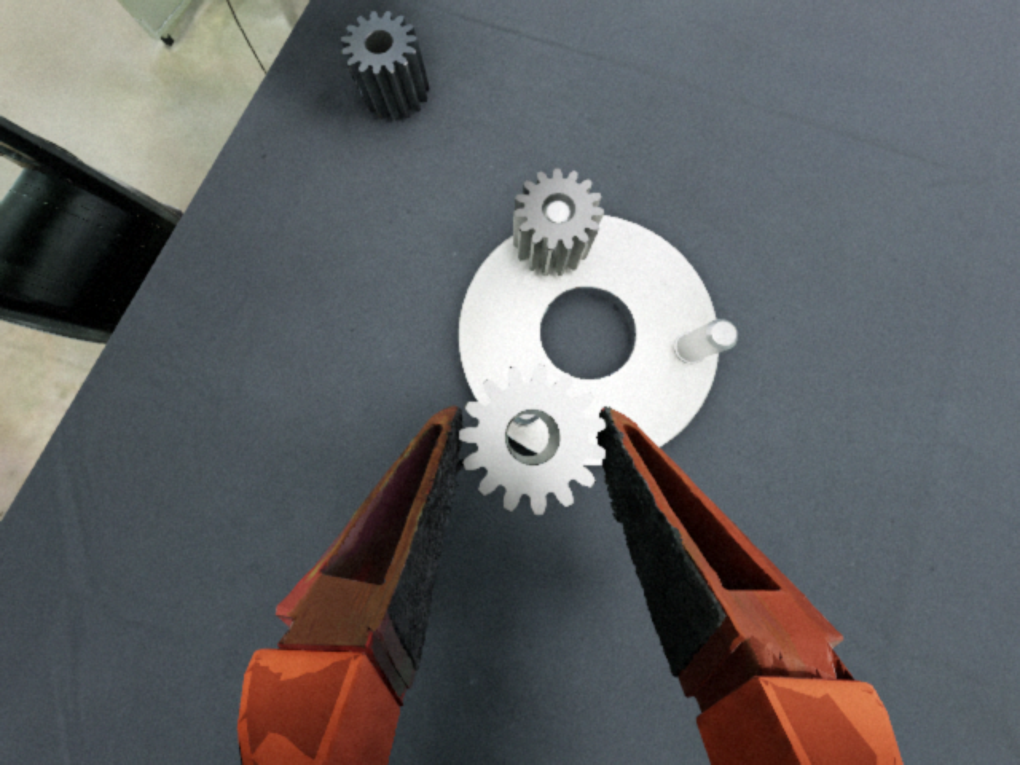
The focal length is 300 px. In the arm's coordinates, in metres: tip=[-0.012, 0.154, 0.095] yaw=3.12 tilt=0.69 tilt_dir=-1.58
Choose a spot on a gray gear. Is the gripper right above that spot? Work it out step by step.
Gray gear: pixel (399, 61)
Spot straight below the gripper: (523, 430)
Offset right in the image ≈ -0.074 m
Offset up in the image ≈ 0.195 m
Image right, in the arm's axes = (cos(yaw), sin(yaw)) = (cos(3.12), sin(3.12)) = (-1.000, 0.022)
Image up, in the arm's axes = (-sin(yaw), cos(yaw)) = (-0.022, -1.000)
Move = offset right × image right + offset up × image up = -0.074 × (-1.000, 0.022) + 0.195 × (-0.022, -1.000) = (0.070, -0.197) m
Target = tip + move = (-0.012, 0.154) + (0.070, -0.197) = (0.058, -0.043) m
Length of the move = √(0.070² + (-0.197)²) = 0.209 m
Lined up (within 0.02 m)? 0.209 ≥ 0.02, so no
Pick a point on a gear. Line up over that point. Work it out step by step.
Gear: pixel (568, 251)
Spot straight below the gripper: (523, 430)
Offset right in the image ≈ 0.017 m
Offset up in the image ≈ 0.082 m
Image right, in the arm's axes = (cos(yaw), sin(yaw)) = (cos(3.12), sin(3.12)) = (-1.000, 0.022)
Image up, in the arm's axes = (-sin(yaw), cos(yaw)) = (-0.022, -1.000)
Move = offset right × image right + offset up × image up = 0.017 × (-1.000, 0.022) + 0.082 × (-0.022, -1.000) = (-0.019, -0.082) m
Target = tip + move = (-0.012, 0.154) + (-0.019, -0.082) = (-0.031, 0.072) m
Length of the move = √((-0.019)² + (-0.082)²) = 0.084 m
Lined up to begin with (within 0.02 m)? 0.084 ≥ 0.02, so no
